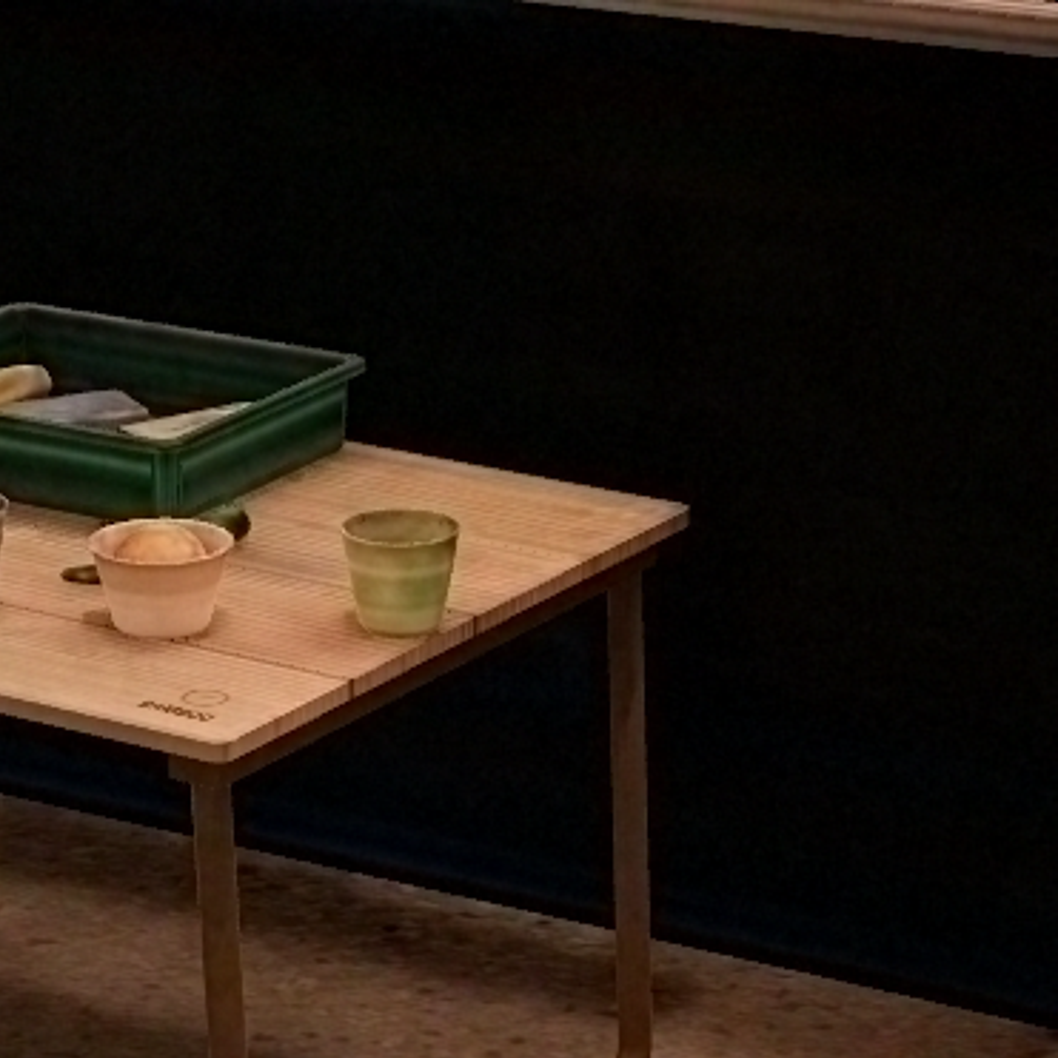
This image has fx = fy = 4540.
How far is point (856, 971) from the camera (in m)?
3.547
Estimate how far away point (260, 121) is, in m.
3.644
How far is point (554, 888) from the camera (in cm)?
368.5
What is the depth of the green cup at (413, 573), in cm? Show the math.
Real size ≈ 6.8 cm
Edge pixels: (348, 573), (452, 573)
Size in the image = 452 - 348 = 104 px
Depth = focal length × real size / size in the image = 4540 × 6.8 / 104 = 296.8 cm
